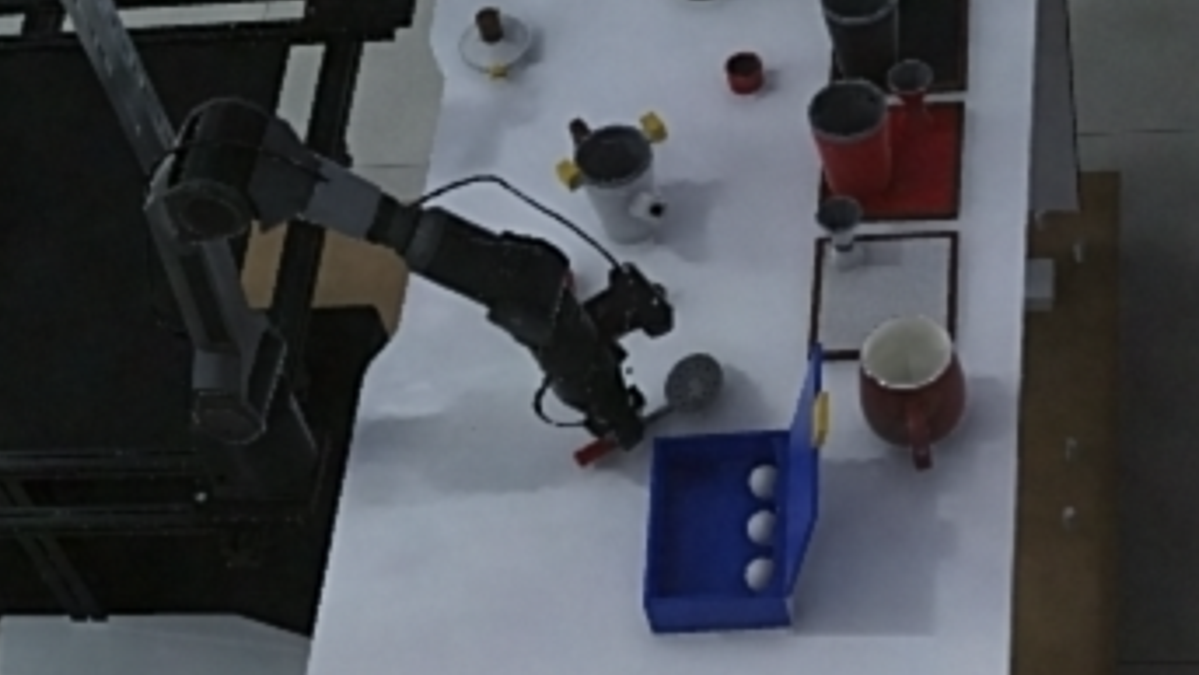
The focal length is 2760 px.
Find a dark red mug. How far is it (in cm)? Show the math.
Position in the image: (924, 414)
Edge pixels: (860, 393), (967, 393)
Apparent span = 967 - 860 = 107 px
True span ~ 9.1 cm
Depth = focal length * true span / apparent span = 2760 * 9.1 / 107 = 234.7 cm
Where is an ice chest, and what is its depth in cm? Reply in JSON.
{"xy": [690, 477], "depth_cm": 237.5}
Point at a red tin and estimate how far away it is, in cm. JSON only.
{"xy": [851, 141], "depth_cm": 244.4}
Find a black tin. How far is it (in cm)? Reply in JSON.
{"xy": [872, 1], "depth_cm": 257.6}
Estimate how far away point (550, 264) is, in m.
2.197
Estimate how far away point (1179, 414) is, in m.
3.283
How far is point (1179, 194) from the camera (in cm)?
345.8
